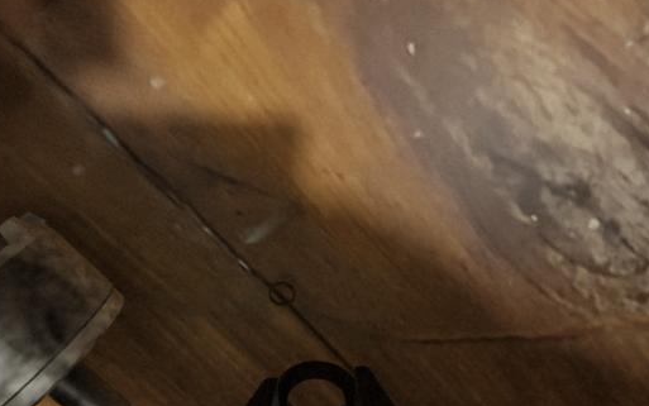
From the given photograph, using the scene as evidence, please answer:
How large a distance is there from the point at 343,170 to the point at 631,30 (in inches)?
3.50

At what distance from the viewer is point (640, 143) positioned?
0.438 ft

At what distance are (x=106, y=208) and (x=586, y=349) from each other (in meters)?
0.17

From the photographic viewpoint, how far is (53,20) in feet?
0.41

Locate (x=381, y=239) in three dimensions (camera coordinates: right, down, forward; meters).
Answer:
(0.018, 0.012, 0.149)

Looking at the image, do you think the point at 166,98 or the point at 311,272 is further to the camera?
the point at 311,272

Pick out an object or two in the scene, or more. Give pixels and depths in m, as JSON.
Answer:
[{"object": "silver motor rotor", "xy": [33, 335], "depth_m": 0.116}]

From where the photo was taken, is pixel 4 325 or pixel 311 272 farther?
pixel 311 272

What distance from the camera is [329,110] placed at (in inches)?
5.22

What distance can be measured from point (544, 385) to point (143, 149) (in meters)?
0.16

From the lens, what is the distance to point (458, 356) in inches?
6.54

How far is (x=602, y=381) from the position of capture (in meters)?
0.17

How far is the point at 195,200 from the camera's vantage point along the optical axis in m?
0.15

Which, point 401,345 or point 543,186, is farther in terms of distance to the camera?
point 401,345

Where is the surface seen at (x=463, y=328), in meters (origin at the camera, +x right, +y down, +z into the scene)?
(0.048, 0.043, 0.161)

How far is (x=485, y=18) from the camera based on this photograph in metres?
0.12

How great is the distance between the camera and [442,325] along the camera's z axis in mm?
161

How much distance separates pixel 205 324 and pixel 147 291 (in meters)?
0.02
